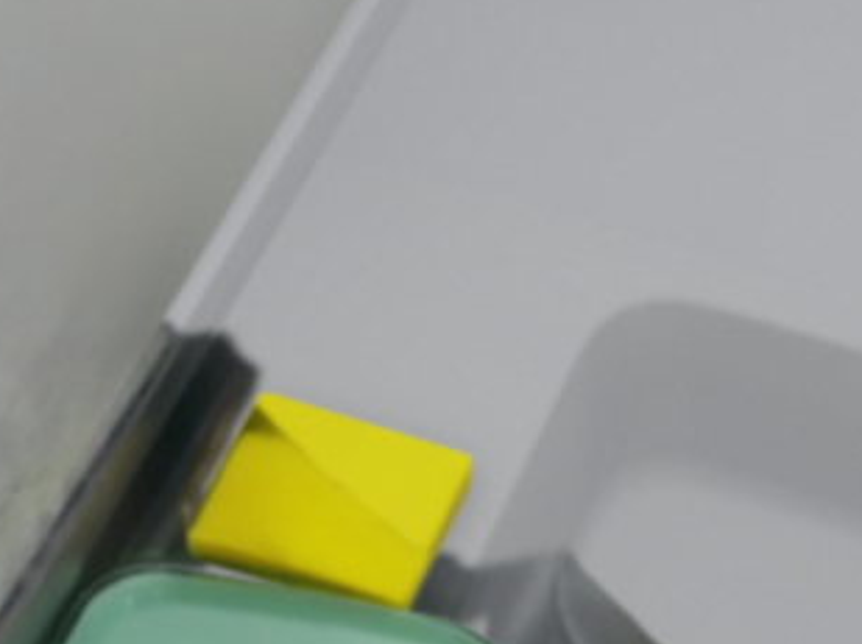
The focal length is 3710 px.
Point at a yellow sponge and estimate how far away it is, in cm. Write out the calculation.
Pixel: (299, 511)
Edges: (217, 471), (443, 541)
Span in the image = sqrt((443 - 217)^2 + (541 - 471)^2) = 237 px
Physical span: about 11.0 cm
Distance from the camera = focal length * physical span / span in the image = 3710 * 11.0 / 237 = 172.2 cm
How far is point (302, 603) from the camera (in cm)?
167.9
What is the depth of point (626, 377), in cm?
186.4
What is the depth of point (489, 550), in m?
1.727
